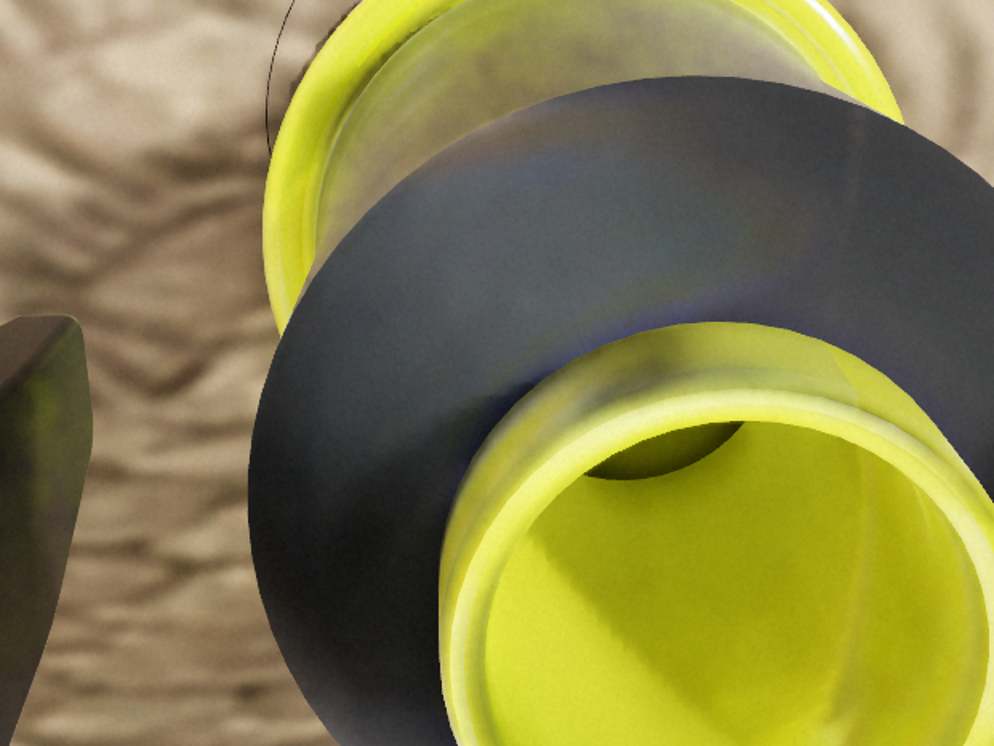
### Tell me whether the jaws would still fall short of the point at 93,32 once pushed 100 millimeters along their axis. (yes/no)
no

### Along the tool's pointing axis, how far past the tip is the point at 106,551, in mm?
40 millimeters

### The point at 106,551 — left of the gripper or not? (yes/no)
yes

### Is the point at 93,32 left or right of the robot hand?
left

